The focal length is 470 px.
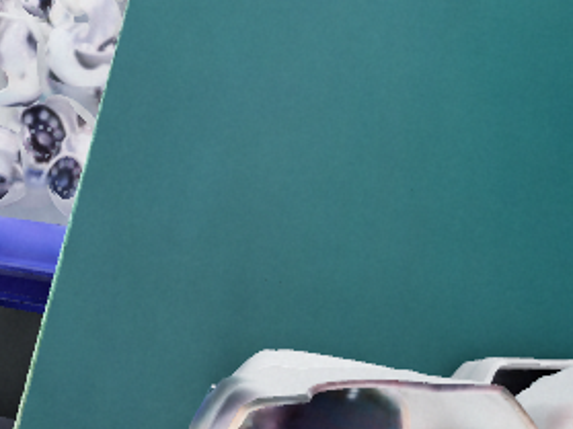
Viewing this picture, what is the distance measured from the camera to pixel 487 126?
0.264 meters

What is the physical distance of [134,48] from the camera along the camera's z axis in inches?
10.22

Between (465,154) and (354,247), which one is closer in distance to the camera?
(354,247)

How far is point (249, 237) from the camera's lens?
231mm

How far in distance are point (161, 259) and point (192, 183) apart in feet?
0.139

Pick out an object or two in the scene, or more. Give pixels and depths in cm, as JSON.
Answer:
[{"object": "white shell", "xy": [19, 42], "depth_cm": 37.9}]

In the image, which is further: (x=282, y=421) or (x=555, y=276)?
(x=555, y=276)

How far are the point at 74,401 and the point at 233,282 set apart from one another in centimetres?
9.2

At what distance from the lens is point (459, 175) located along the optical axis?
10.00 inches

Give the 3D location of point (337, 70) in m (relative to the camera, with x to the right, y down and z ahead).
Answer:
(0.021, -0.073, 0.267)

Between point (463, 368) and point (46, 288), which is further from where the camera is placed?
point (46, 288)

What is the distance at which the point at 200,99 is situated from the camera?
25.3cm

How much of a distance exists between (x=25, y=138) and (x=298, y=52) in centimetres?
29.7

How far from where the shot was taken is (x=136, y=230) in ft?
0.737

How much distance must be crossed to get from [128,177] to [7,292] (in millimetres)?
491

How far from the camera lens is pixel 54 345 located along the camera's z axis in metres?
0.201

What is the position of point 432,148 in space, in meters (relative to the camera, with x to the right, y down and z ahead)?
(0.063, -0.030, 0.257)

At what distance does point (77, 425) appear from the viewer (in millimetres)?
191
